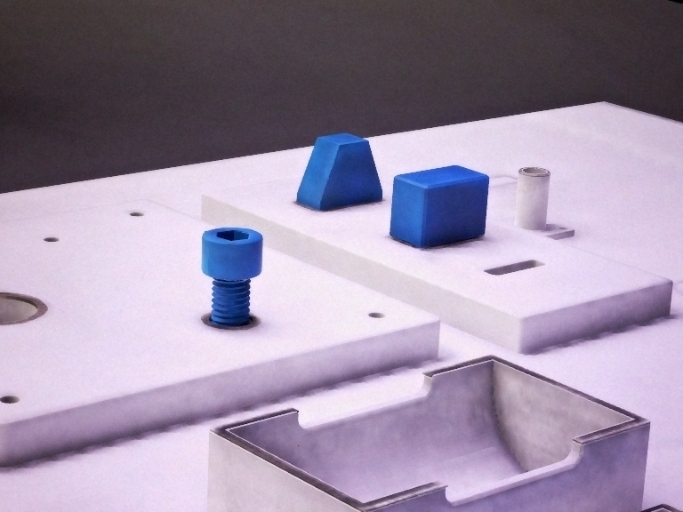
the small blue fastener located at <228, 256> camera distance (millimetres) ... 401
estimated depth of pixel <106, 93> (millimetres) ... 686
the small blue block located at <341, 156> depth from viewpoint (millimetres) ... 496
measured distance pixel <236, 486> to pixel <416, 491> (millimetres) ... 33
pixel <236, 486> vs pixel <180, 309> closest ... pixel <236, 486>
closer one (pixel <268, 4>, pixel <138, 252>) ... pixel <138, 252>
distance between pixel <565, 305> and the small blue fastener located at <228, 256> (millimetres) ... 80
